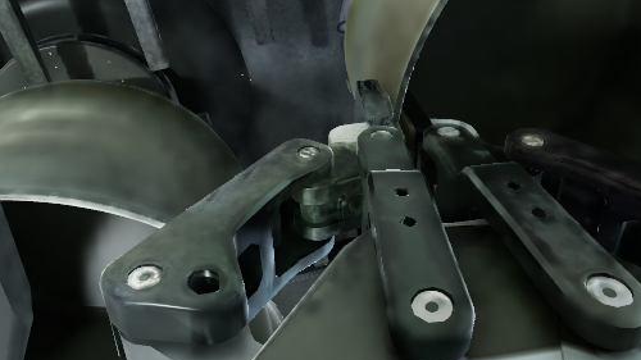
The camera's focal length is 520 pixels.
How much further from the camera does pixel (526, 62) appear to be than pixel (444, 261)?
about 17.9 cm
depth from camera for pixel (501, 142)
about 28.3 cm
What's the camera depth reading for pixel (463, 132)?
about 12.5 cm
Say which is nearer to the lens: pixel (572, 36) or pixel (280, 296).
pixel (572, 36)
I'd like the distance from the camera to pixel (94, 19).
about 28.9 cm
